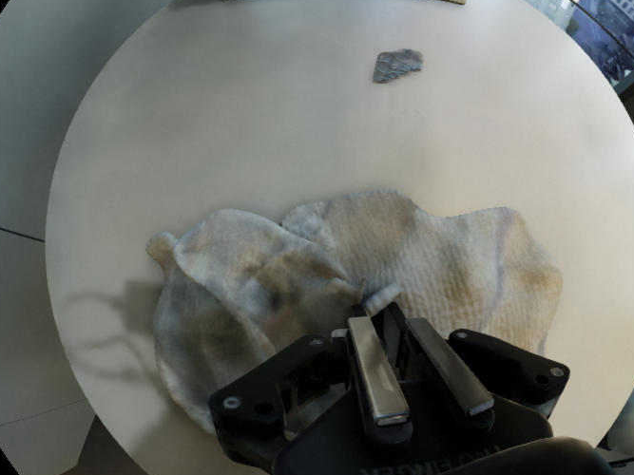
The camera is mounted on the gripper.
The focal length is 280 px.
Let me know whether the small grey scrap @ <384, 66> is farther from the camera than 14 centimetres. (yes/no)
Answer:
Yes
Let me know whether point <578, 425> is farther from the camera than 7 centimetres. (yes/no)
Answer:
Yes
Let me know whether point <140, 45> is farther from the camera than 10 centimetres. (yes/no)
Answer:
Yes
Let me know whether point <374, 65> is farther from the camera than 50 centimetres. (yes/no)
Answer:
No
